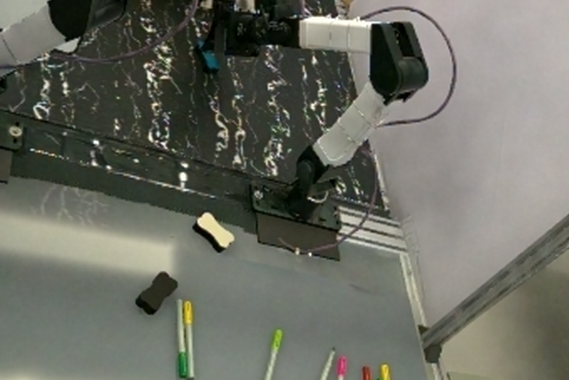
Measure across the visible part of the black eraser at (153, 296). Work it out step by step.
True size ≈ 6.6 cm
Edges: (142, 309), (170, 278)
Size in the image = √((170 - 142)² + (309 - 278)²) = 42 px
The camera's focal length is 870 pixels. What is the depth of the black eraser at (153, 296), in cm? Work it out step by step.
Distance = focal length · true size / size in the image = 870 · 6.6 / 42 = 136.7 cm
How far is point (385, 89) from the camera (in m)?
1.474
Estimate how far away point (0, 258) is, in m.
1.260
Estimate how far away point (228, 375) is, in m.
1.363
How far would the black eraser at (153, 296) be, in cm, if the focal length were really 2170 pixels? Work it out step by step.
Distance = focal length · true size / size in the image = 2170 · 6.6 / 42 = 341.0 cm
